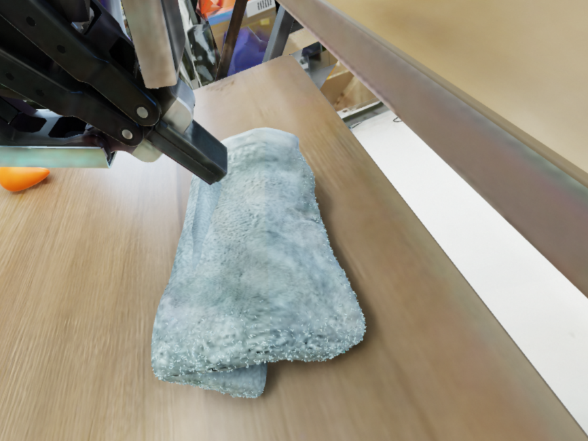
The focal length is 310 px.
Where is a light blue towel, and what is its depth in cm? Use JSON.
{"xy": [260, 308], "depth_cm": 13.6}
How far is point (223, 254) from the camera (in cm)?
16.8
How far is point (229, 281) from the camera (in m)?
0.154
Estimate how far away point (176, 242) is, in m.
0.247
